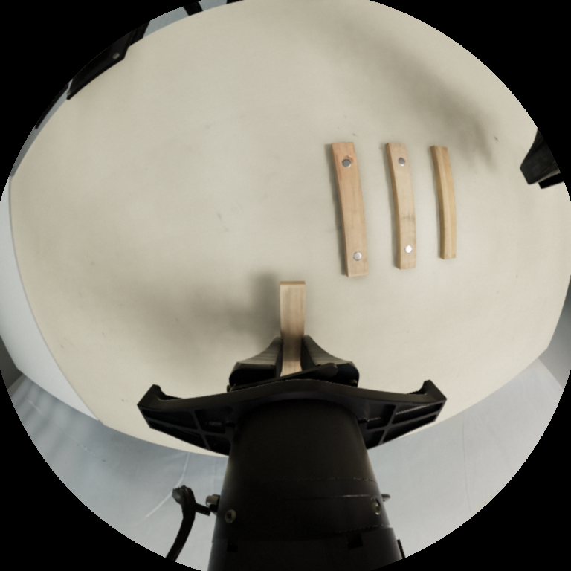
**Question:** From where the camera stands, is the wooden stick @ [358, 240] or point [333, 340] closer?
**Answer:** wooden stick @ [358, 240]

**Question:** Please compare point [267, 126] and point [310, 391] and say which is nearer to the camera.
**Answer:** point [310, 391]

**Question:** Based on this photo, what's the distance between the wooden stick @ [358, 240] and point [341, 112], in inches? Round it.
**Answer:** 4

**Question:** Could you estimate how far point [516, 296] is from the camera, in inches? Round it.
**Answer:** 7

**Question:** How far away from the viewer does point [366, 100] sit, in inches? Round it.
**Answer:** 5

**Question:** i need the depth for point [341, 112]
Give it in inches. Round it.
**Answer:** 5

